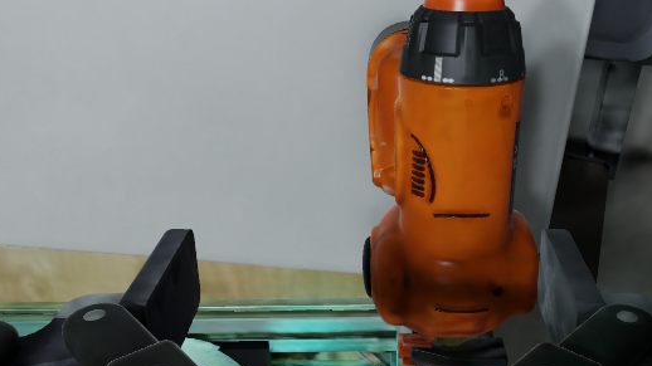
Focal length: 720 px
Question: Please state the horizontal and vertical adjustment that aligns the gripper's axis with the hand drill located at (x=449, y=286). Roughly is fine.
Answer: About 3 centimeters right and 6 centimeters down.

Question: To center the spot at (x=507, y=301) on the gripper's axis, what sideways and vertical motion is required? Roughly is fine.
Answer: Needs 5 centimeters right and 8 centimeters down to point at the spot at (x=507, y=301).

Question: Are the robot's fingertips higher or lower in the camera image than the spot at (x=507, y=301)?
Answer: The robot's fingertips are higher in the camera image.

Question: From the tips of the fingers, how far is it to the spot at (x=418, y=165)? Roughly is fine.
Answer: About 10 centimeters.

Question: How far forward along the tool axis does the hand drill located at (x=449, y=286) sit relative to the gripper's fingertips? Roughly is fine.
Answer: Approx. 8 centimeters.

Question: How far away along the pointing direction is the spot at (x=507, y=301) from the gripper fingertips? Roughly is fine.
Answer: 9 centimeters.

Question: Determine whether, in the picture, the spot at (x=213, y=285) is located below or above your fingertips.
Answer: The spot at (x=213, y=285) appears below the fingertips in the picture.

